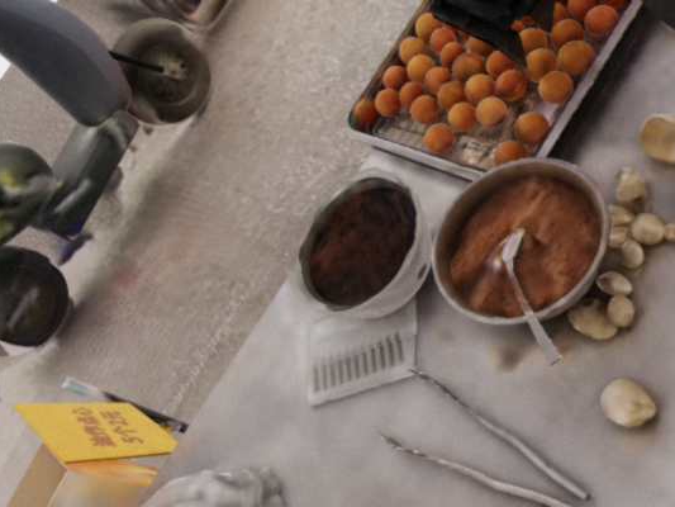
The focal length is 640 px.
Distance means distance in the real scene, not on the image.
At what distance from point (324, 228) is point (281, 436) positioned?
266 millimetres

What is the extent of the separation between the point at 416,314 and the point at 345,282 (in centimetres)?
9.2

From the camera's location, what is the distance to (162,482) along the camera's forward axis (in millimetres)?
890

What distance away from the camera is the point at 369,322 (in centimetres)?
78.9

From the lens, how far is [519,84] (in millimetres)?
756

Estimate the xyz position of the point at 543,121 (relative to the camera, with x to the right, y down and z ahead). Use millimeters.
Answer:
(231, -148, 709)

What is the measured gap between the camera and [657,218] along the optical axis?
62.9 centimetres

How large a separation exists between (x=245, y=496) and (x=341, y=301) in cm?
26.6

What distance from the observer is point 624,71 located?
2.381 feet

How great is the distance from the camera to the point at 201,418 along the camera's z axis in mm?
897

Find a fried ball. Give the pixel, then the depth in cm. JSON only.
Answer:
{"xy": [517, 86], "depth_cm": 75.6}

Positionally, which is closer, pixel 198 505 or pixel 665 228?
pixel 665 228

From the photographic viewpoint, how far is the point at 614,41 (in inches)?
27.56

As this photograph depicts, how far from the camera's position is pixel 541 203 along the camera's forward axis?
648 millimetres

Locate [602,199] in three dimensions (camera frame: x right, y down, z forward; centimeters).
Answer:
(24.9, -5.1, 59.3)

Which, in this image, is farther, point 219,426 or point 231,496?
point 219,426

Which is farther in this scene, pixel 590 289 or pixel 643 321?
pixel 590 289

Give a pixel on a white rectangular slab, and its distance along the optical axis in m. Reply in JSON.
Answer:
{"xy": [372, 359], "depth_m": 0.758}

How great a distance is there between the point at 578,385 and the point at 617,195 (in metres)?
0.197
